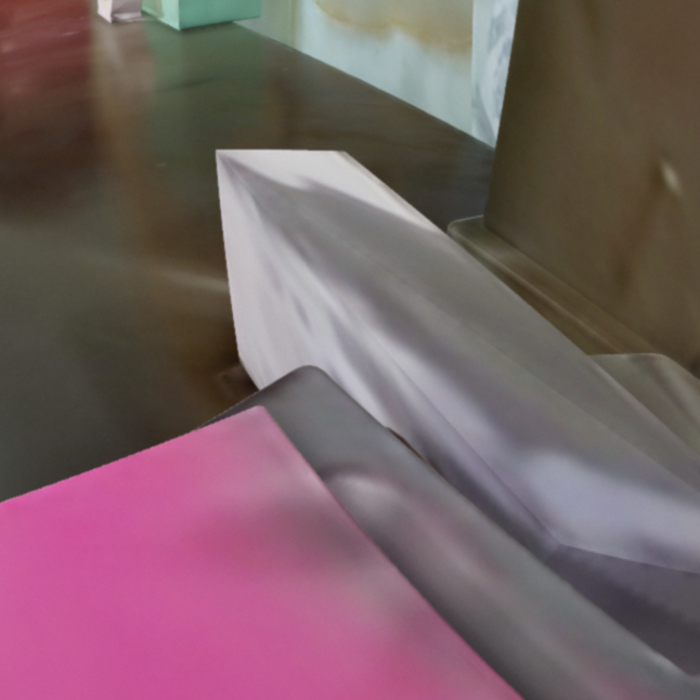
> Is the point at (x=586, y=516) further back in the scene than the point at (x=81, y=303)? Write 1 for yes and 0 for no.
0
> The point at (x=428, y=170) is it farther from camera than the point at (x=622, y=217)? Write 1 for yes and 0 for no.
1
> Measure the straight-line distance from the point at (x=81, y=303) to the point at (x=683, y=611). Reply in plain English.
roughly 20.5 centimeters
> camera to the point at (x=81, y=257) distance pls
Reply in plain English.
Somewhere near 21.3 centimeters.
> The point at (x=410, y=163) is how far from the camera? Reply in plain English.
Roughly 27.8 centimeters from the viewpoint.
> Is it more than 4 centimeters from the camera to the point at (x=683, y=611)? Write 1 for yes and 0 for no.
1
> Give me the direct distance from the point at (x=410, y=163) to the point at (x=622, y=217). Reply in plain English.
Approximately 16.7 centimeters.
